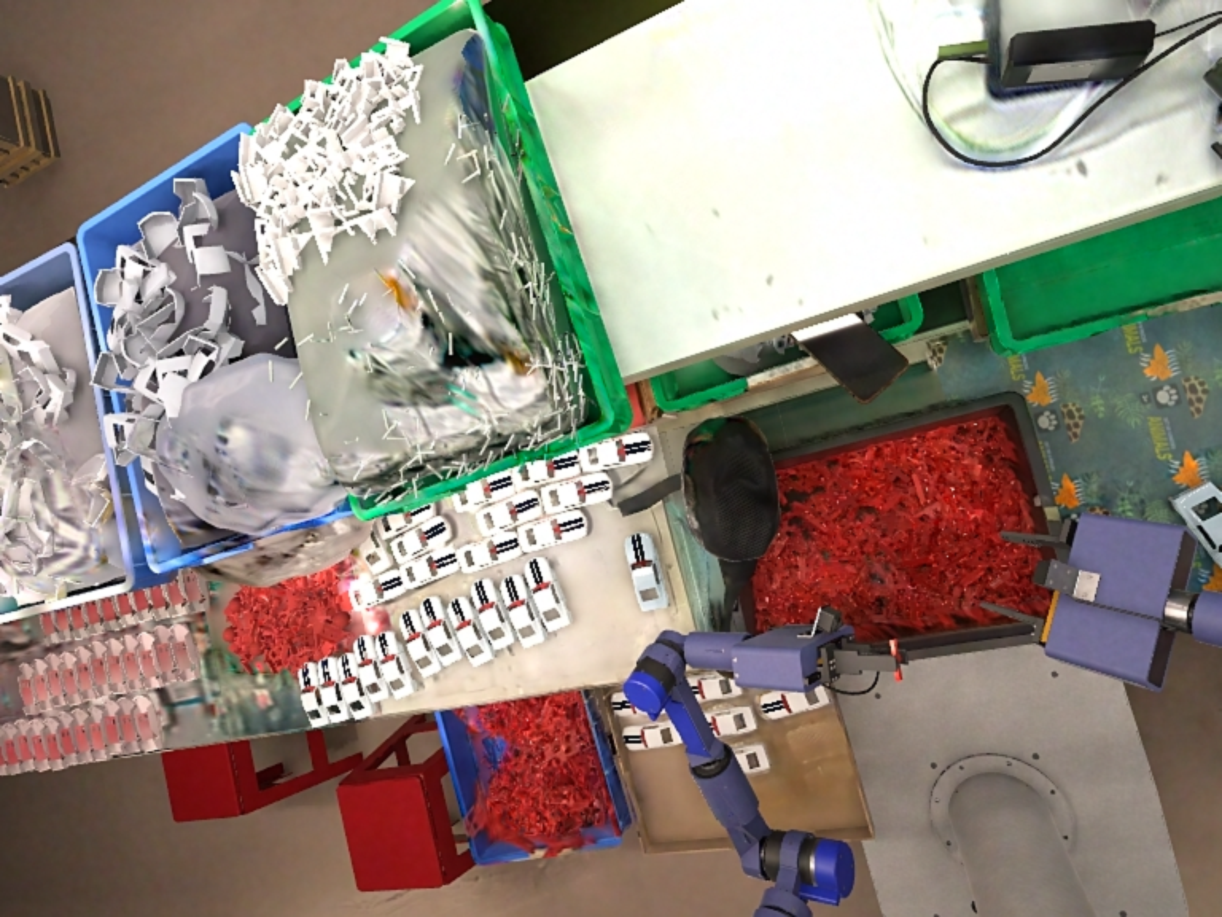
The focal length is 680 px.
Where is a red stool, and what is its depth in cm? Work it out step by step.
Location: (382, 817)
Edges: (380, 745), (420, 887)
Apparent size = √((420 - 380)² + (887 - 745)²) = 148 px
Actual size ≈ 40.4 cm
Depth = focal length · actual size / apparent size = 680 · 40.4 / 148 = 185.6 cm
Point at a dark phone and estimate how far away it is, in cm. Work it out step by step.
Location: (842, 357)
Edges: (828, 372), (871, 326)
Apparent size = √((871 - 828)² + (372 - 326)²) = 63 px
Actual size ≈ 7.8 cm
Depth = focal length · actual size / apparent size = 680 · 7.8 / 63 = 84.2 cm
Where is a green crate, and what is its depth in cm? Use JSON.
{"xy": [616, 417], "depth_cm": 76.9}
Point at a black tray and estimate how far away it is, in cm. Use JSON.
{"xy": [1041, 511], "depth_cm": 88.9}
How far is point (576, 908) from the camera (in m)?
2.028
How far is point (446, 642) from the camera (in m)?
1.278
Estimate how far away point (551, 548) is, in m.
1.232
